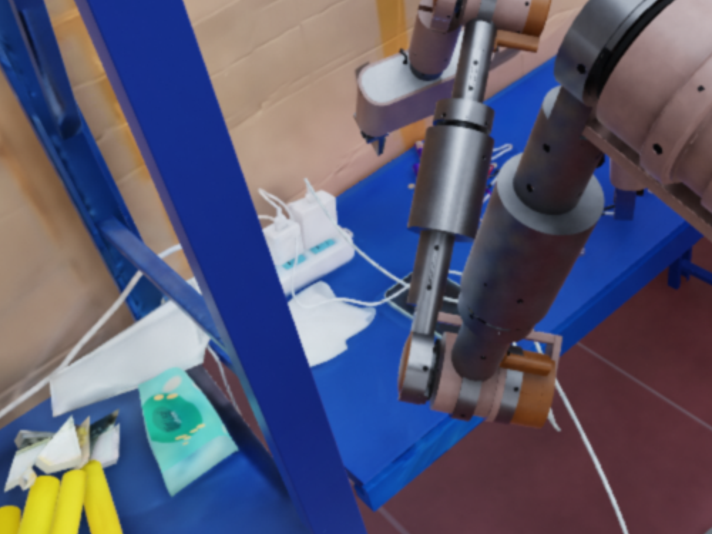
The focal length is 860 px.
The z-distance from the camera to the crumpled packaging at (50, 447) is 36 in.
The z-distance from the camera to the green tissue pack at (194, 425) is 36 in.
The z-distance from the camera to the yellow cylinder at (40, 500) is 35 in.
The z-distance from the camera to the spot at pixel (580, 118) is 18 in.
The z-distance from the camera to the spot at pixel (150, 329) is 41 in.
